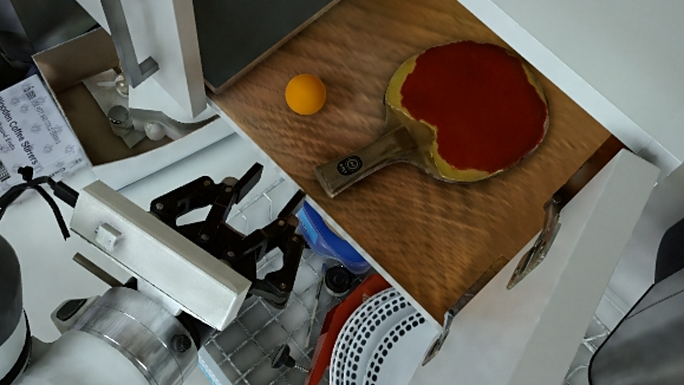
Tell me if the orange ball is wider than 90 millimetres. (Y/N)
N
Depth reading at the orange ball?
roughly 814 millimetres
